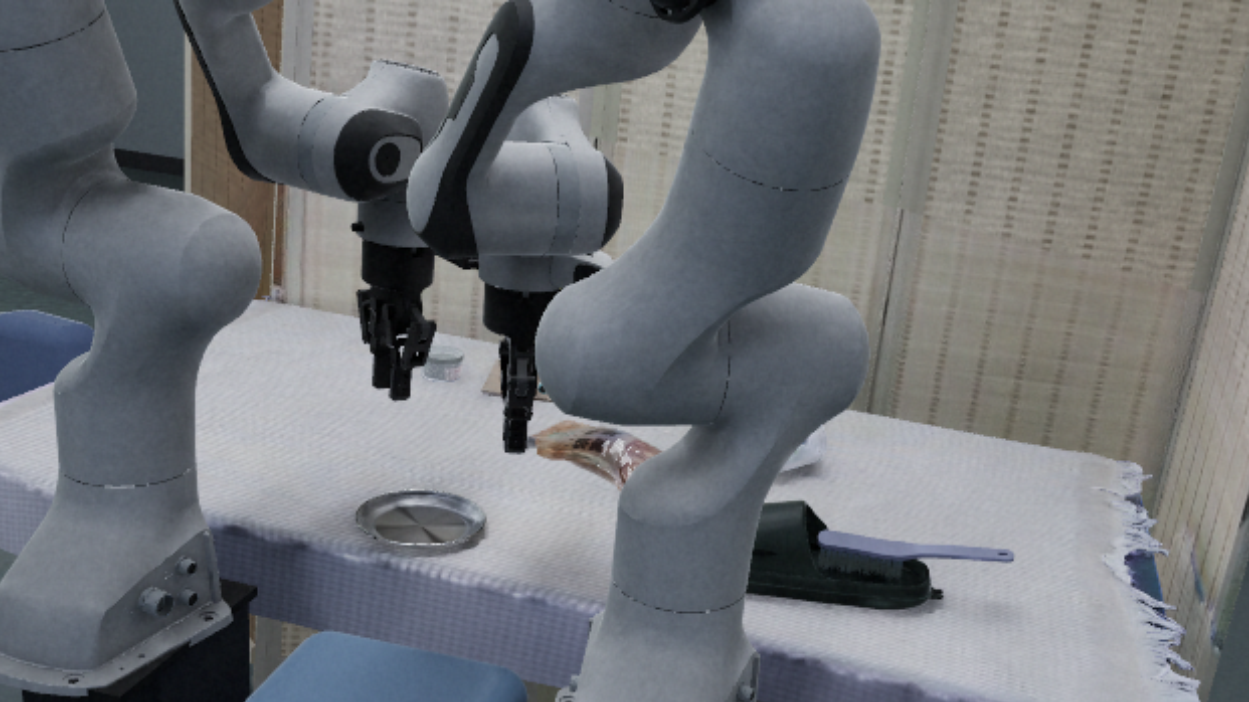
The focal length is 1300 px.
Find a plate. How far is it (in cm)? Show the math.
Location: (427, 513)
Opposite edges: (356, 518), (486, 518)
Size in the image = 486 − 356 = 130 px
Physical size ≈ 13.6 cm
Depth = focal length × physical size ÷ size in the image = 1300 × 13.6 ÷ 130 = 136.0 cm
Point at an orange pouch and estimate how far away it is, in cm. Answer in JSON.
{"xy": [594, 443], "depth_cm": 128.2}
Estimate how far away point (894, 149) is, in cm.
195.6
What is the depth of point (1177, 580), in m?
1.935
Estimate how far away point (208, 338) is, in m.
1.065
